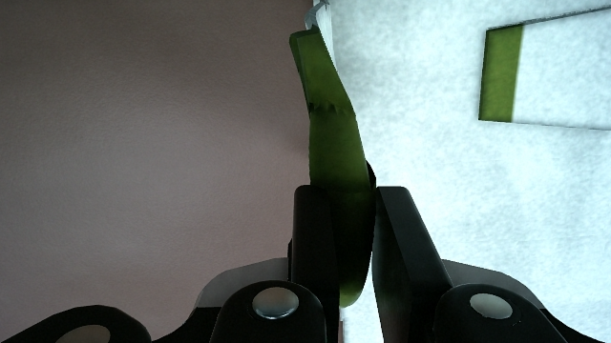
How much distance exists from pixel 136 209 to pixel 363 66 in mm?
195

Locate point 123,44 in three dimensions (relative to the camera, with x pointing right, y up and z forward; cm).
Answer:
(-11.6, 8.1, 26.0)

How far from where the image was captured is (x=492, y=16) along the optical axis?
256 mm

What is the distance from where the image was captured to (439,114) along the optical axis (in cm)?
28.0

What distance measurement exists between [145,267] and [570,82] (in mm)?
337

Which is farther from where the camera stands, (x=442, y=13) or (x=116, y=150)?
(x=116, y=150)

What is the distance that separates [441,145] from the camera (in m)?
0.29

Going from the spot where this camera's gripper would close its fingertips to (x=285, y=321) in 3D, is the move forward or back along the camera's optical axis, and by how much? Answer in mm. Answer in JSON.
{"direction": "back", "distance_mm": 48}

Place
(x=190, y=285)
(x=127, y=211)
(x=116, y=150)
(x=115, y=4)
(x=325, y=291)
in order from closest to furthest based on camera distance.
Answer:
(x=325, y=291) → (x=115, y=4) → (x=116, y=150) → (x=127, y=211) → (x=190, y=285)

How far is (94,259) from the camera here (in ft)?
1.05

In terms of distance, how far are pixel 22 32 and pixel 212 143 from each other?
0.13m

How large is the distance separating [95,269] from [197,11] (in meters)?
0.22

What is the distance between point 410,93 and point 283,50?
0.294 feet

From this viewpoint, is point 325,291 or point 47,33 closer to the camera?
point 325,291

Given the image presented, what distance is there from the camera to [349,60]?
0.26 meters

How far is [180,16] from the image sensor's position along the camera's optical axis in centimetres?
25.5

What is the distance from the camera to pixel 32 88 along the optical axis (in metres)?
0.27

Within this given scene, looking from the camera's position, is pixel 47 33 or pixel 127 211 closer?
pixel 47 33

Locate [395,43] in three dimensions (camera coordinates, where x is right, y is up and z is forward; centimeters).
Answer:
(5.8, 8.2, 26.0)

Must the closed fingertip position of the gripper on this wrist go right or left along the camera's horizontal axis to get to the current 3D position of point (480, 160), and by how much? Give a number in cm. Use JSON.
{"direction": "right", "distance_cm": 11.9}

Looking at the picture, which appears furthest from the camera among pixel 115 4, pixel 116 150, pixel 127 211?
pixel 127 211

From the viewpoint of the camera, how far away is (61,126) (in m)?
0.28

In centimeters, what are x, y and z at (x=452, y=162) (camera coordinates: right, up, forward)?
(10.6, 0.7, 29.5)

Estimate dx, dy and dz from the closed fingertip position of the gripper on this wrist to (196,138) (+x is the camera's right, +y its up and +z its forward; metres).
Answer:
(-0.085, 0.035, 0.196)

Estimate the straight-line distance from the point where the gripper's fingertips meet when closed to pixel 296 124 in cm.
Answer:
19.8

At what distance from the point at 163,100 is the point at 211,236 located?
11.0cm

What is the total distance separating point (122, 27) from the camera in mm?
256
